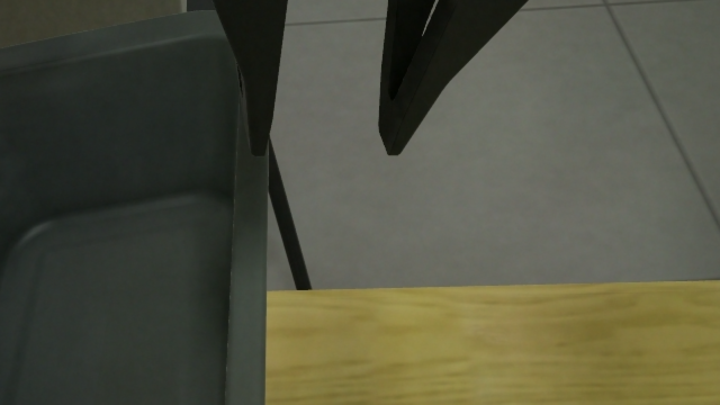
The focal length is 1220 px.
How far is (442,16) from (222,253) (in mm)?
149

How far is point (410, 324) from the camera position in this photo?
637 mm

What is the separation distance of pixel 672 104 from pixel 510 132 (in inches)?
11.78

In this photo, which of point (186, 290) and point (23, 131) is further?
point (23, 131)

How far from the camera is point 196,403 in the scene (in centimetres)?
36.0

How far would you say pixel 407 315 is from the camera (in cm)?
64.2

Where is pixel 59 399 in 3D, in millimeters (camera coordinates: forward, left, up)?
(371, 92, -60)

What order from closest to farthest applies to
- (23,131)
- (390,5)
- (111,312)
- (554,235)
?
(390,5) → (111,312) → (23,131) → (554,235)

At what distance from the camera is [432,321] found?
63.8 centimetres

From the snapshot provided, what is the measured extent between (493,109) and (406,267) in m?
0.44

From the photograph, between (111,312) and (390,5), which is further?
(111,312)

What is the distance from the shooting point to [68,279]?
41.3cm

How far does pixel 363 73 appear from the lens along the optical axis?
2206 millimetres

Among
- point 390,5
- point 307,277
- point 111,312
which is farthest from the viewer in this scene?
point 307,277

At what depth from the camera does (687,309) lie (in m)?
0.64

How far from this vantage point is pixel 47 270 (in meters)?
0.42

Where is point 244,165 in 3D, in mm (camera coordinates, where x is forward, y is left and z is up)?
(350, 33, 11)

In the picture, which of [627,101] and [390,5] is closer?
[390,5]

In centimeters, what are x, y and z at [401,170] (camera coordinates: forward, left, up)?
(197.9, -6.7, 5.2)

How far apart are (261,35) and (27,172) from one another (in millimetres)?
180

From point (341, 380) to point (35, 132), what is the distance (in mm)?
238

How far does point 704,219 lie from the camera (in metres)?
1.87
